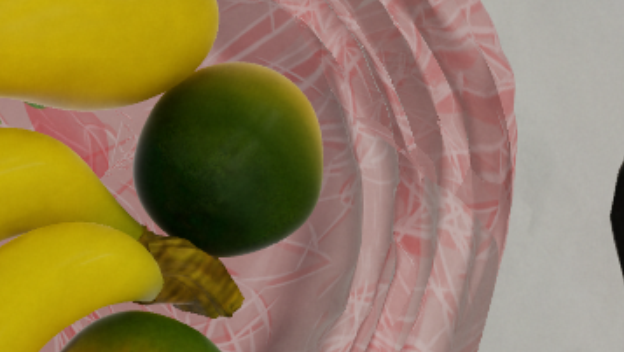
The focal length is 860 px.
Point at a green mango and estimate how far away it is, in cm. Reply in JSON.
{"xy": [250, 153], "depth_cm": 31.1}
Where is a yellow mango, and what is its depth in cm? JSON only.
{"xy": [70, 4], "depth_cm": 28.5}
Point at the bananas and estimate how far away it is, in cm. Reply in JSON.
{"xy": [88, 260], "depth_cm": 26.9}
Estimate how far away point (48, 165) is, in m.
0.290
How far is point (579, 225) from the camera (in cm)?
55.7
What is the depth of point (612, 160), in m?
0.605
